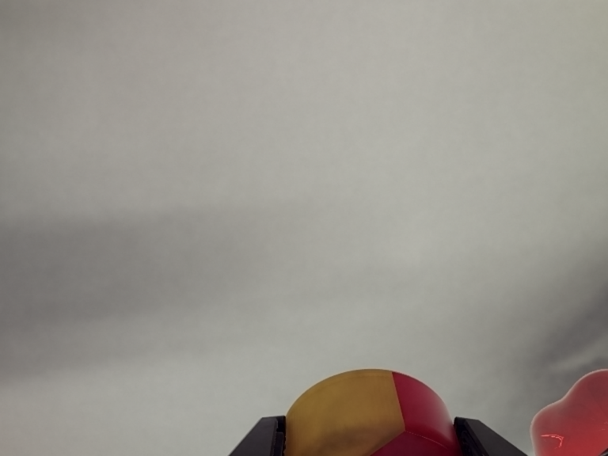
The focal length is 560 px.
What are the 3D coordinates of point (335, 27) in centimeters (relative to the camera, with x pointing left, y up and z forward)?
(-0.7, 4.4, 12.3)

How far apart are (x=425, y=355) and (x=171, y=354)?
89 millimetres

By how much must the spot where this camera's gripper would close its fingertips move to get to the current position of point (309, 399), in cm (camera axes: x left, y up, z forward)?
(1.0, 0.5, -0.2)

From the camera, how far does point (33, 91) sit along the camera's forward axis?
11.6cm

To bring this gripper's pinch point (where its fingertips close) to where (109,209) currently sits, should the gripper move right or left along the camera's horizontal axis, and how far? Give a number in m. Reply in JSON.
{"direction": "left", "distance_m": 0.058}

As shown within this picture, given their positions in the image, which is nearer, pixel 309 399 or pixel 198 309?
pixel 309 399

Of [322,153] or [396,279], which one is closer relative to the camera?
[322,153]

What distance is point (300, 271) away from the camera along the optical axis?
0.16m

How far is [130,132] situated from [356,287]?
8.2cm

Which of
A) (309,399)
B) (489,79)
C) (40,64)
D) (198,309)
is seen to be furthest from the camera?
(198,309)

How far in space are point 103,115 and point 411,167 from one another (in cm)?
7.8

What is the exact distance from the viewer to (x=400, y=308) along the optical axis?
18.2cm

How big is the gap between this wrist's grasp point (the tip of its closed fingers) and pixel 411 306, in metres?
0.09

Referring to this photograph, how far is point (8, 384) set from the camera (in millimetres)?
161

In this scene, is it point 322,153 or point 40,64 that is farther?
point 322,153

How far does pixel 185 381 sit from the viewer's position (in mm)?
178

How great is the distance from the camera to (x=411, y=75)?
5.29 inches

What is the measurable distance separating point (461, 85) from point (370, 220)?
43 millimetres

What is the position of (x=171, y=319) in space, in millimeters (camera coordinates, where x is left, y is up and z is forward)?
(38, -26, 161)

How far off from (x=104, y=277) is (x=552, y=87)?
12.7 centimetres

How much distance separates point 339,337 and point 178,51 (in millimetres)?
105

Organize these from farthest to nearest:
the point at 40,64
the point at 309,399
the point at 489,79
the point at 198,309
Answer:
the point at 198,309 > the point at 489,79 > the point at 40,64 > the point at 309,399

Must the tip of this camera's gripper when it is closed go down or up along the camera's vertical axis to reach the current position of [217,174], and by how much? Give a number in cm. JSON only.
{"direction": "up", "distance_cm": 4.6}

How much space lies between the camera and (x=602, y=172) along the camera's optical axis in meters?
0.17

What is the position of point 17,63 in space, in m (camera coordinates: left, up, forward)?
(0.058, 0.033, 0.113)

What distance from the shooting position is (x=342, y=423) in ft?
0.27

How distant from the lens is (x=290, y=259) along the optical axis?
0.16 meters
